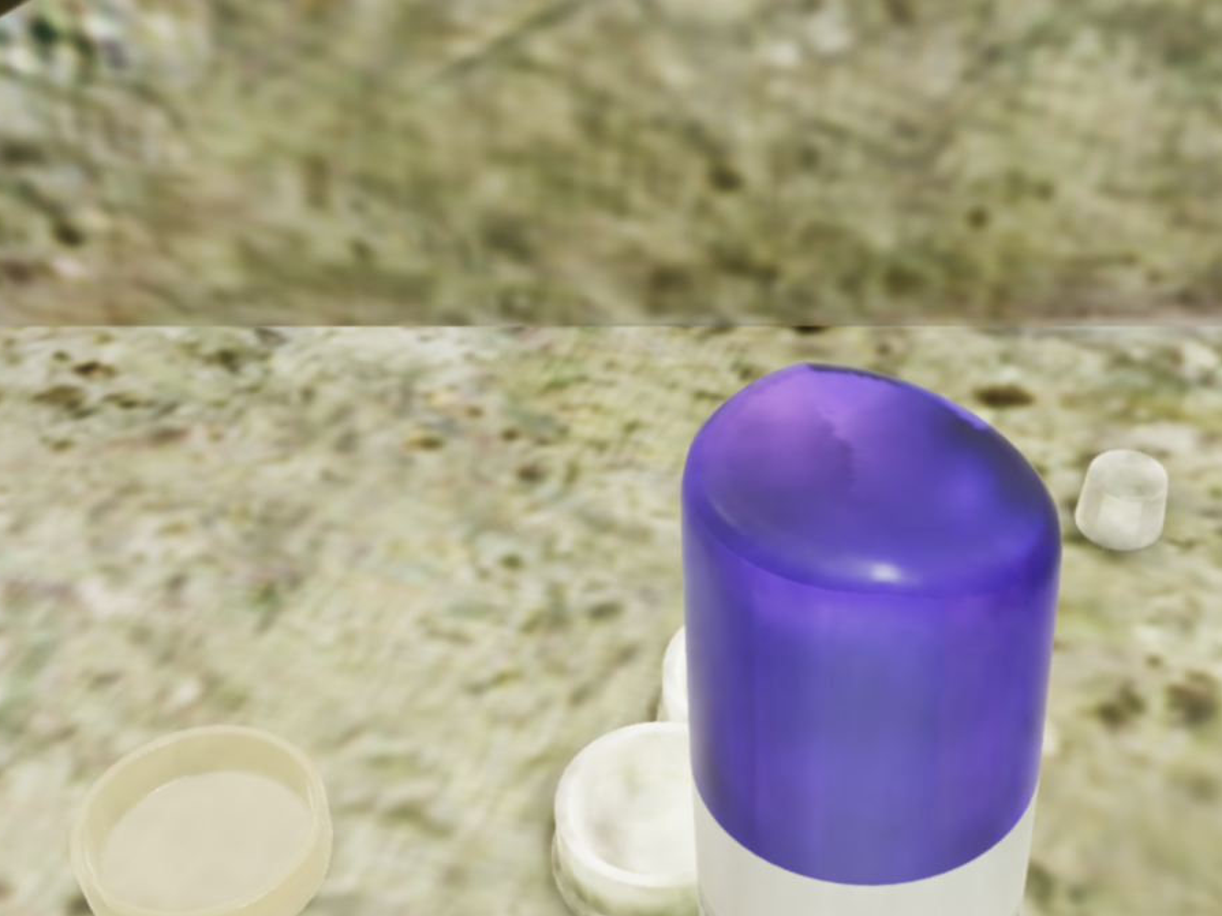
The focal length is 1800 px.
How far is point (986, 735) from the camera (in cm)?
15.7
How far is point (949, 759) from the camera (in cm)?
15.7
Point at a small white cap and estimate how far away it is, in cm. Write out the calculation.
Pixel: (1129, 512)
Edge pixels: (1114, 549), (1129, 450)
Apparent span = √((1129 - 1114)² + (549 - 450)²) = 100 px
True span ≈ 1.8 cm
Depth = focal length · true span / apparent span = 1800 · 1.8 / 100 = 32.4 cm
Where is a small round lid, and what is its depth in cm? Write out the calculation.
Pixel: (194, 840)
Edge pixels: (75, 873), (329, 810)
Apparent span = √((329 - 75)² + (873 - 810)²) = 262 px
True span ≈ 3.6 cm
Depth = focal length · true span / apparent span = 1800 · 3.6 / 262 = 24.7 cm
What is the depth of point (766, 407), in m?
0.159
